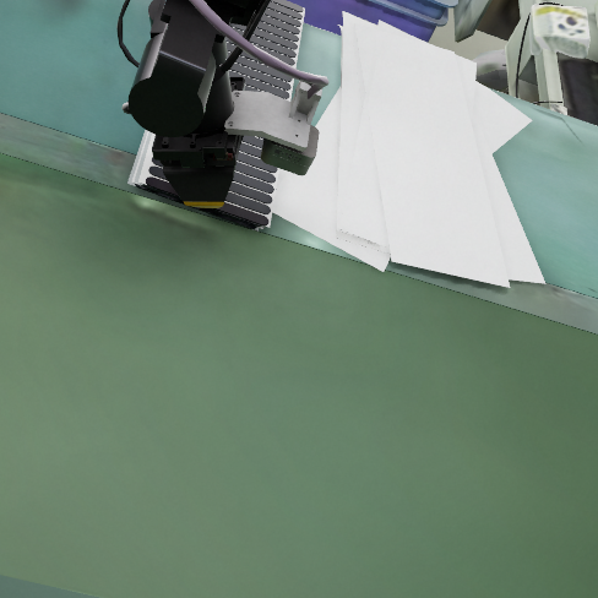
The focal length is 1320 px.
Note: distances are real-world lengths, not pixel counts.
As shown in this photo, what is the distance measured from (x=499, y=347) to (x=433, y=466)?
0.569ft

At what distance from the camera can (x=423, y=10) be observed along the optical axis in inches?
93.22

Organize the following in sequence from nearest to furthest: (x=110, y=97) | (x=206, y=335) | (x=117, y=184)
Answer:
1. (x=206, y=335)
2. (x=117, y=184)
3. (x=110, y=97)

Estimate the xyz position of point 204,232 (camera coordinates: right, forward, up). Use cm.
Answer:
(-8.3, 115.7, 5.8)

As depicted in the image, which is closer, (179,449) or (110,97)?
(179,449)

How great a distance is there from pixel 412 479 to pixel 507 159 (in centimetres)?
47.6

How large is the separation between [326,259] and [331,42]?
340 mm

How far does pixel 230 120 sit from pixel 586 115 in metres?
0.936

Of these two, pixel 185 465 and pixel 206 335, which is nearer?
pixel 185 465

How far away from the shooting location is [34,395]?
0.973 meters

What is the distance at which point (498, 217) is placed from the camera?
1.323 metres

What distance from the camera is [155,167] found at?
3.863 feet

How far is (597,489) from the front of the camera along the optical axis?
3.674 feet

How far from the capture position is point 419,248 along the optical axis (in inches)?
48.69

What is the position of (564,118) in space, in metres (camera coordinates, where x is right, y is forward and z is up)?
(0.303, 1.501, 0.206)

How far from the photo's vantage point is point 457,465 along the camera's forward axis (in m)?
1.080

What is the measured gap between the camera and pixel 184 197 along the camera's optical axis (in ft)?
3.707
